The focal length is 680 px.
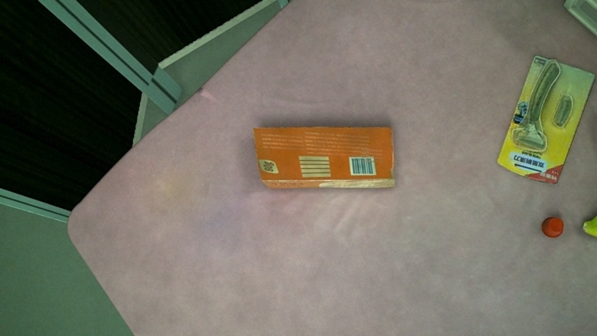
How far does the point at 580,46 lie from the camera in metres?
1.06

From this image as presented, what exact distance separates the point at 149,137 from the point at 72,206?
41.7cm

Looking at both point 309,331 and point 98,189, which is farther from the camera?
point 98,189

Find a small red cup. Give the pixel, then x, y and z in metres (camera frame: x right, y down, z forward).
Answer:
[552,225], at (0.369, 0.083, 0.981)

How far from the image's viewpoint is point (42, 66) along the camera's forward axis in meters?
1.29

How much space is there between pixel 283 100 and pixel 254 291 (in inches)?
12.40

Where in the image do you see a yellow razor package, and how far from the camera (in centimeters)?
(549, 135), 103.6 centimeters

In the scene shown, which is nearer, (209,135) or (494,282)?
(494,282)

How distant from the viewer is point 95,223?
1121 mm

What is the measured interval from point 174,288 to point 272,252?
0.552 feet

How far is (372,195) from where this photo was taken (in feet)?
3.48

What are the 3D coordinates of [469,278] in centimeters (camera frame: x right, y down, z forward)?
(25.5, 16.5, 101.0)

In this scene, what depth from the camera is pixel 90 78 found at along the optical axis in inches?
58.39

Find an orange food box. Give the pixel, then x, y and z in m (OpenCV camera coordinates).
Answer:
(348, 153), at (0.077, -0.023, 1.029)

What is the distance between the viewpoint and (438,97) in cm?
107.8

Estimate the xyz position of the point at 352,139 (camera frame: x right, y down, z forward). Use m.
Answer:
(0.082, -0.044, 1.033)

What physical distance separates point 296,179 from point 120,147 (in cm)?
77.0

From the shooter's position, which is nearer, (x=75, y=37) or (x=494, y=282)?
(x=494, y=282)

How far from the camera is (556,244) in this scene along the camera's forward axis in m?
1.00

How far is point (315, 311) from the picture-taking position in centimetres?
103.4
